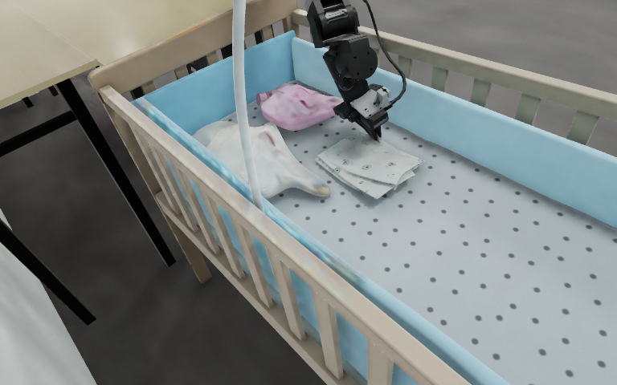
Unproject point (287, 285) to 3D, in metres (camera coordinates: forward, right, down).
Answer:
(0.579, -0.030, 0.133)

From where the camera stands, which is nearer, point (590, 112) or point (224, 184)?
point (224, 184)

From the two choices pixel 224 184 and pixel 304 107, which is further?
pixel 304 107

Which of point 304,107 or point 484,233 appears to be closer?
point 484,233

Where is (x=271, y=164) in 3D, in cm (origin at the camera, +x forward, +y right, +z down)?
(79.0, -7.1, -5.4)

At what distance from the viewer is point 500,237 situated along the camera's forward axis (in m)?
0.676

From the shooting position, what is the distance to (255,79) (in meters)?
1.031

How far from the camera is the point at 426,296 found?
2.021ft

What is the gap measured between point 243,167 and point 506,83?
19.90 inches

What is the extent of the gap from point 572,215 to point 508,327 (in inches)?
10.09

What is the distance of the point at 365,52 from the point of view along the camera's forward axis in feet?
2.313

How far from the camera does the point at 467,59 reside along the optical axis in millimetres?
747

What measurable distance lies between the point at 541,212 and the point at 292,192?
0.446m

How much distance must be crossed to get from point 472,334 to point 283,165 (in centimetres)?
44.1

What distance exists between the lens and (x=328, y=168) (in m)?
0.833

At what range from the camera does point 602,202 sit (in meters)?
0.653

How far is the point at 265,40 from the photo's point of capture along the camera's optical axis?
3.422 feet
